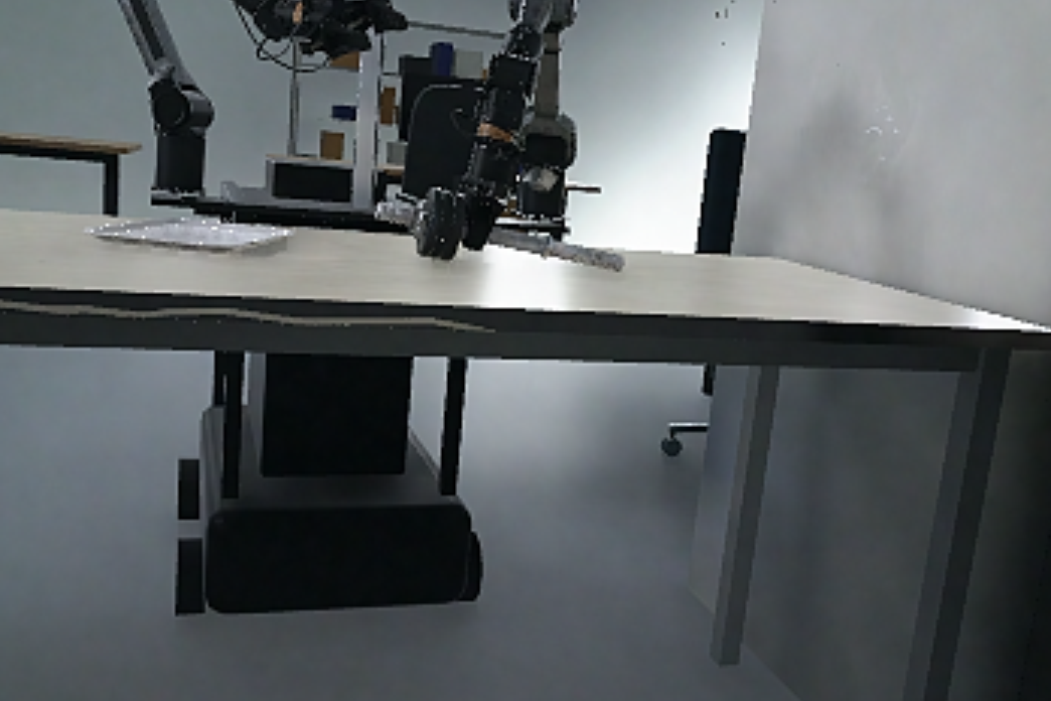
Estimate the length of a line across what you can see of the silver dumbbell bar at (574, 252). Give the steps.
Physical size ≈ 19.7 cm
Edge pixels: (489, 237), (625, 261)
Size in pixels = √((625 - 489)² + (261 - 237)²) = 138 px
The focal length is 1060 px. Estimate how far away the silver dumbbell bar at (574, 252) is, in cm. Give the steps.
Distance = focal length · physical size / size in pixels = 1060 · 19.7 / 138 = 151.3 cm
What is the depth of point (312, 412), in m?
2.013
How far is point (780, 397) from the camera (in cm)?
197.0
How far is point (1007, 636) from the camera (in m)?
1.403
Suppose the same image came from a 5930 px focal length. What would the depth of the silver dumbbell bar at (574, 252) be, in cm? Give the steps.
Distance = focal length · physical size / size in pixels = 5930 · 19.7 / 138 = 846.5 cm
